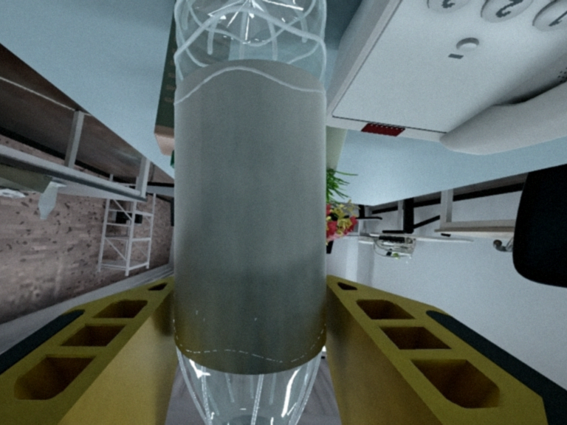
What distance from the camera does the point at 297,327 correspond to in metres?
0.064

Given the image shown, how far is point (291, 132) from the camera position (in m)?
0.064

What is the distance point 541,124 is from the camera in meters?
0.174

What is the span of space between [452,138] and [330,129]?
133 mm

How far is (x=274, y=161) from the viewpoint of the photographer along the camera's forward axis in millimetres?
61

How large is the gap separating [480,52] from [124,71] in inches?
12.86

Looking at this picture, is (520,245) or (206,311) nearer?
(206,311)

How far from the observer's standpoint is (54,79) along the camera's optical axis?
0.860 feet

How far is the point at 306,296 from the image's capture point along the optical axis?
0.219 feet

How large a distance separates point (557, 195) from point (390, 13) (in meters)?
0.936

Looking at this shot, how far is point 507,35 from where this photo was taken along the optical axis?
146mm

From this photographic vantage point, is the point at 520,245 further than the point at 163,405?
Yes

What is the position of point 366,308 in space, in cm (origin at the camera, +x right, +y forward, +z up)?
(2.4, 7.6, -2.9)

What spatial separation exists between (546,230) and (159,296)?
1.059 metres

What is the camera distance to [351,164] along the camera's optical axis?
53.9cm

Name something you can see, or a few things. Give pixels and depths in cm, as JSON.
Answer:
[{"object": "clear water bottle", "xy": [258, 111], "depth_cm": 6.0}]

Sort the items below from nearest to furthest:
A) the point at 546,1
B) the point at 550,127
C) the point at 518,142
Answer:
the point at 546,1 < the point at 550,127 < the point at 518,142

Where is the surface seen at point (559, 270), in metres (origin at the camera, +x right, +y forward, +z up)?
(0.722, 0.759, -0.156)
